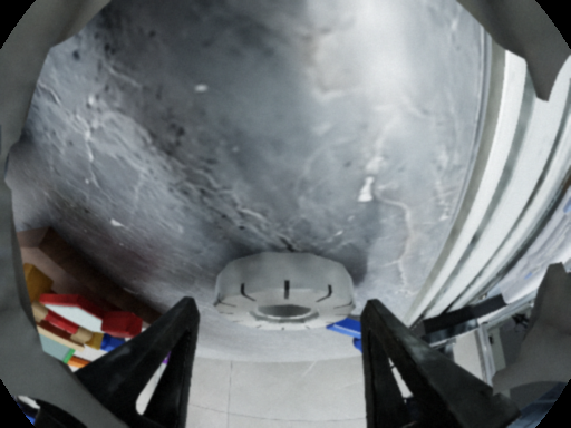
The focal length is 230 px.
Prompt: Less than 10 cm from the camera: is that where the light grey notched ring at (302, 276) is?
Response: yes

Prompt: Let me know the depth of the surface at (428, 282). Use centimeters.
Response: approximately 12.4 cm

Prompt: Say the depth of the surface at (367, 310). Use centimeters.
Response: approximately 9.2 cm

